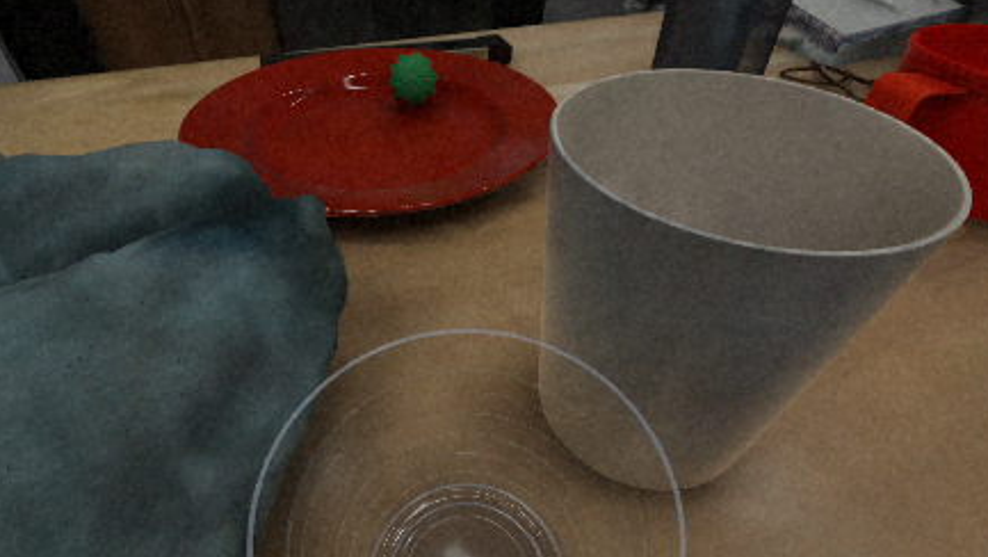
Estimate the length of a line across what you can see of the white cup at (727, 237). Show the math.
Physical size ≈ 10.0 cm
Edge pixels: (575, 89), (842, 349)
Size in pixels = √((842 − 575)² + (349 − 89)²) = 373 px
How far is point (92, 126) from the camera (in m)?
0.389
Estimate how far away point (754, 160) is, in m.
0.176
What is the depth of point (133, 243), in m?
0.157
